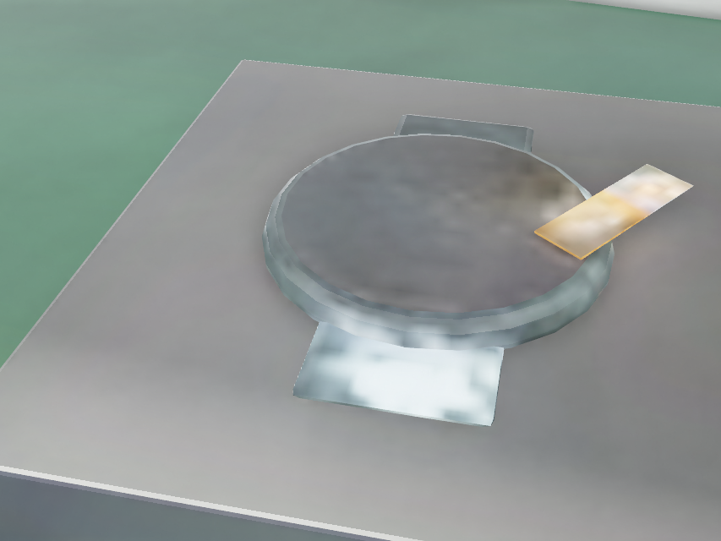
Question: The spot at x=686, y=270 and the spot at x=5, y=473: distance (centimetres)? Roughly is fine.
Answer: 8 centimetres

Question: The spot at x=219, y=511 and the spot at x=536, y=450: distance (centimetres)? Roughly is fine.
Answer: 3 centimetres

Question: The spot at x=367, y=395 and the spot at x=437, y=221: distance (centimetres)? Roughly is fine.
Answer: 3 centimetres

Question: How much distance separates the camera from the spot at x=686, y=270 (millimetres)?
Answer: 105 millimetres

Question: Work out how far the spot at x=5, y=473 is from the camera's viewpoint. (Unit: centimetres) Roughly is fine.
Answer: 8 centimetres

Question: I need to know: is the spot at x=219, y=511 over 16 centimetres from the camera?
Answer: no

